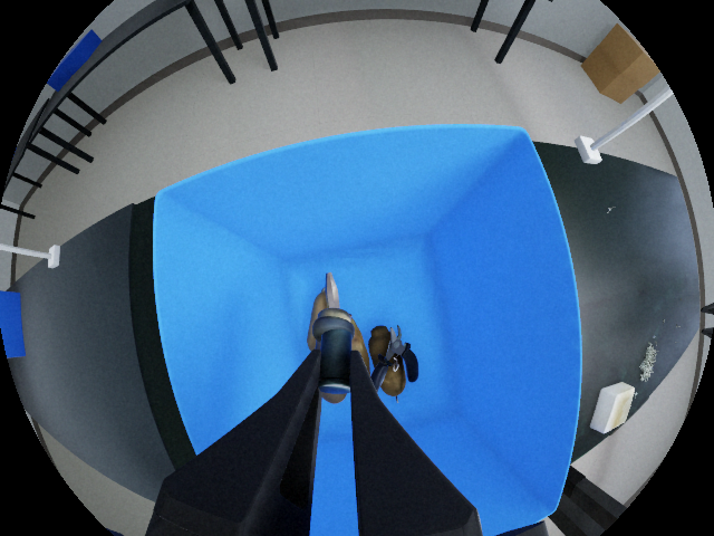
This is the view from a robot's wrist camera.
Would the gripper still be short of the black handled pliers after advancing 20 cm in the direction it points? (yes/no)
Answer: No
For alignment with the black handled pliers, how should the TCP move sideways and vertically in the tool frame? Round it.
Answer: 6 cm to the right and 12 cm down
